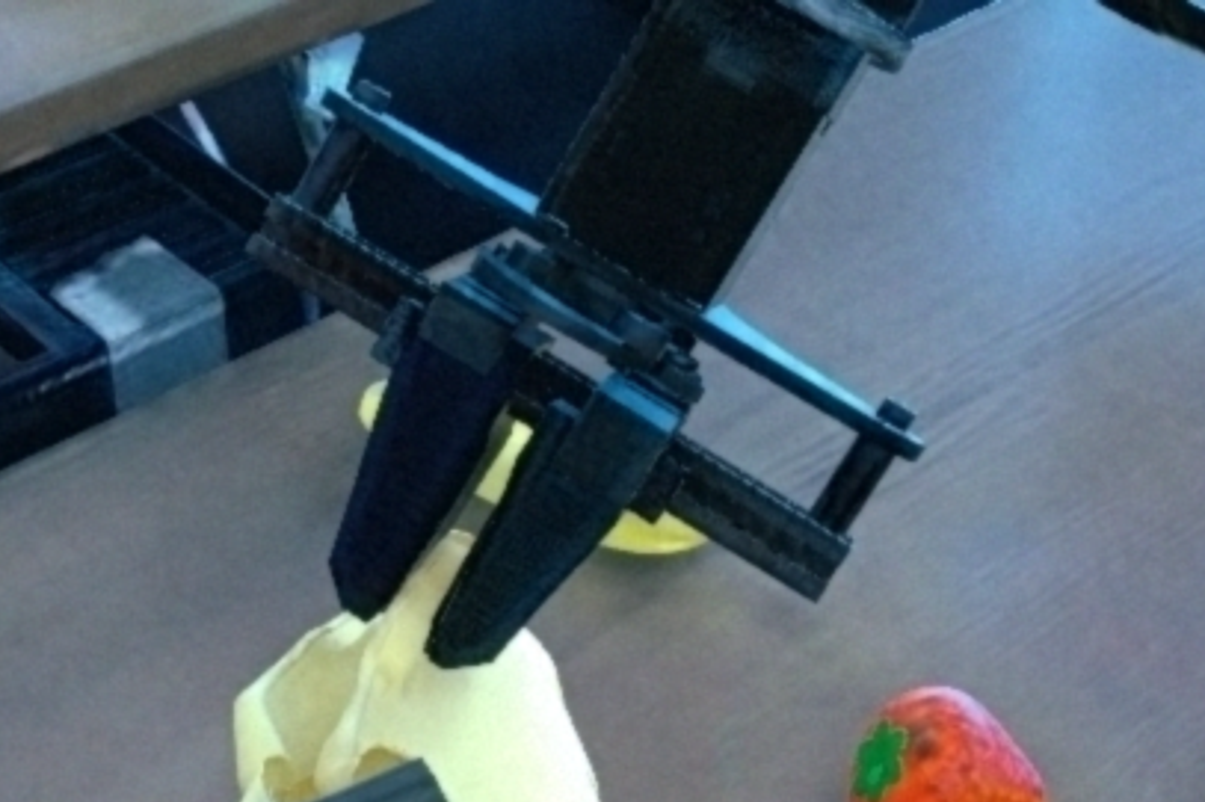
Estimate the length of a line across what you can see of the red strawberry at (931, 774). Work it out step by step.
Physical size ≈ 3.9 cm
Edges: (847, 795), (1020, 752)
Size in the image = sqrt((1020 - 847)^2 + (795 - 752)^2) = 178 px
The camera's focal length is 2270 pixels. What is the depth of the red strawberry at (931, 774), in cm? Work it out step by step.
Depth = focal length * physical size / size in the image = 2270 * 3.9 / 178 = 49.7 cm
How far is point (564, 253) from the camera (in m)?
0.323
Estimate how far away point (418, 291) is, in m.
0.333
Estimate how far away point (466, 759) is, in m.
0.342
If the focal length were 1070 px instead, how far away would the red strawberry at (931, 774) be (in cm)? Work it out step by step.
Depth = focal length * physical size / size in the image = 1070 * 3.9 / 178 = 23.4 cm
